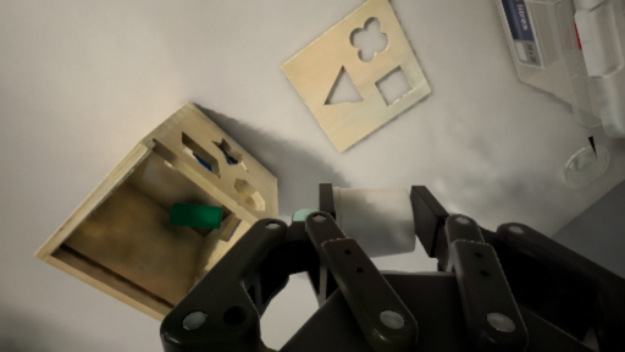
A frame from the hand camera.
### What depth would a depth sensor at the camera report for the green cylinder seen at (x=189, y=212), in centimetres? Reply in plain English.
Close to 36.9 cm.

### Still short of the wooden sorter lid board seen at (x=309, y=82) after the jaws advance 10 cm straight ahead?
Yes

### The green cylinder seen at (x=189, y=212), left of the hand or right of it? Reply in plain English.
It's left for the green cylinder seen at (x=189, y=212).

### What's the sideways correction so the jaws line up with the wooden sorter lid board, in centimetres? Reply in plain English.
Should be 3.7 cm to the left.

